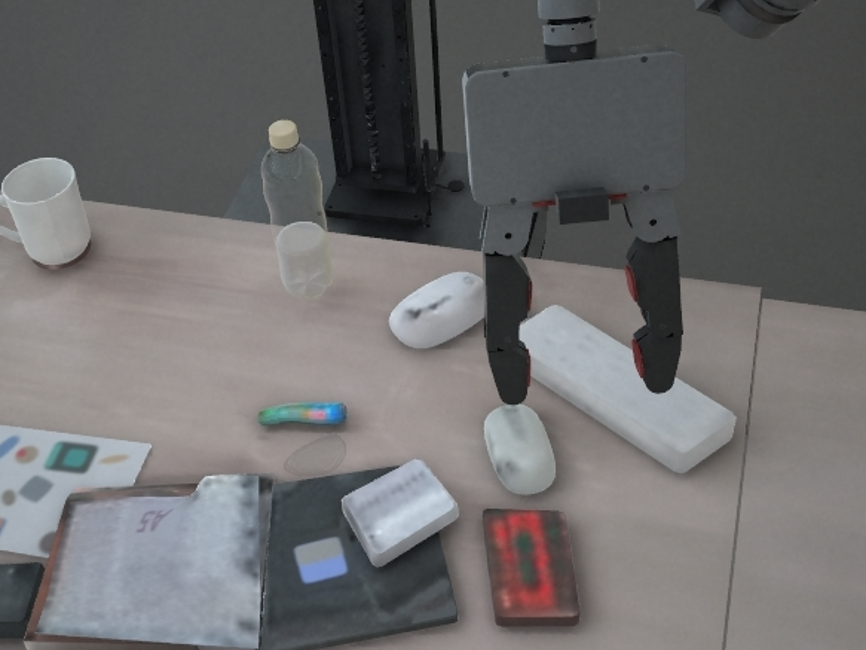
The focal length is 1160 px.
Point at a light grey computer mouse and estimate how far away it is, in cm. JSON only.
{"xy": [516, 454], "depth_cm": 111.0}
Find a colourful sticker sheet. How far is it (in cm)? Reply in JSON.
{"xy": [8, 488], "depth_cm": 118.7}
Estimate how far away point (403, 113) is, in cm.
181.2
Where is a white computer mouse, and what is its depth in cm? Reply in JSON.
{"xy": [455, 302], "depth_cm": 126.0}
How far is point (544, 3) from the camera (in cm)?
92.6
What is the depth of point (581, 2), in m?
0.914
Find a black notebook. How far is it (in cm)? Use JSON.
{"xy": [309, 545], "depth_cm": 108.5}
